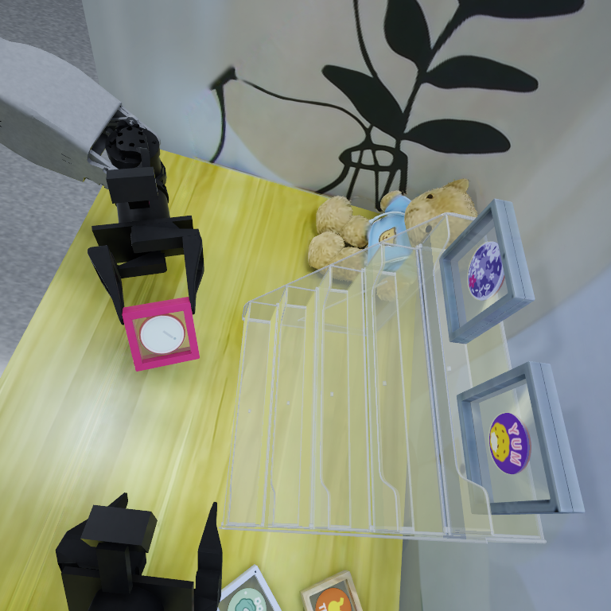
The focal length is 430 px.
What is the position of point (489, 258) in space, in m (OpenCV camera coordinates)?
(0.174, -0.044, 0.410)

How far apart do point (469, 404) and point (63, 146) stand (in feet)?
1.668

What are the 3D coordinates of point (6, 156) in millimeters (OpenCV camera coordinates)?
(-1083, -541, 1568)

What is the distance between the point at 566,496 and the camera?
29.0cm

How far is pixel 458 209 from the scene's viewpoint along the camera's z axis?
638 millimetres

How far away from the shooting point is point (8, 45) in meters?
0.462

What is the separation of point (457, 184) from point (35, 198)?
1.472 meters

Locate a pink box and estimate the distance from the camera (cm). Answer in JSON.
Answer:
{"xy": [154, 346], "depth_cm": 46.3}

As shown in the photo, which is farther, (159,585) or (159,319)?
(159,319)

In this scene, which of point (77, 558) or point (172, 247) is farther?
point (172, 247)

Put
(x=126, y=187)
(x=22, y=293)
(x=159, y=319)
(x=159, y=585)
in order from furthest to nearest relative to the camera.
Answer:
(x=22, y=293) > (x=159, y=319) > (x=126, y=187) > (x=159, y=585)

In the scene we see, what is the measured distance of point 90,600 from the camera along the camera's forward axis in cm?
34.8

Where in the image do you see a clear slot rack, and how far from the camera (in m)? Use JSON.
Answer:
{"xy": [313, 342], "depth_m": 0.567}

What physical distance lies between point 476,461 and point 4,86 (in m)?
0.591

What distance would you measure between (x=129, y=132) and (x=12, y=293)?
1122mm

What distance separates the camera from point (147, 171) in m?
0.410

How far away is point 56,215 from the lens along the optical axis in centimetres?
151.2

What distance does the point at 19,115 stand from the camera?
45.3 cm

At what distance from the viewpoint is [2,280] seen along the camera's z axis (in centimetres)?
137.1
